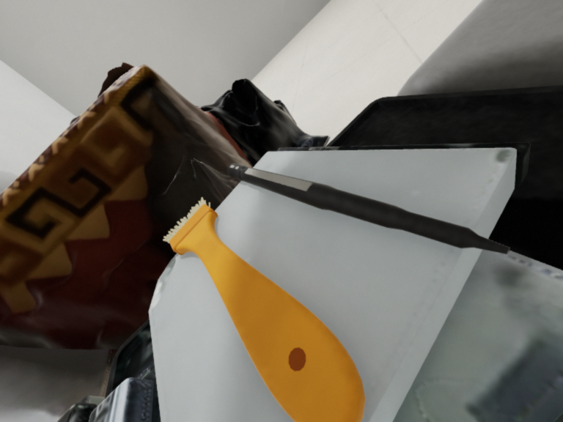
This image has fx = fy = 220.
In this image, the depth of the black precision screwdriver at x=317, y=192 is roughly 3 in.
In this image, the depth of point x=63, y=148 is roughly 9 in.
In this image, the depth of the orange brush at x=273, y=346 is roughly 2 in.
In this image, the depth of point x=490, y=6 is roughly 6 in.
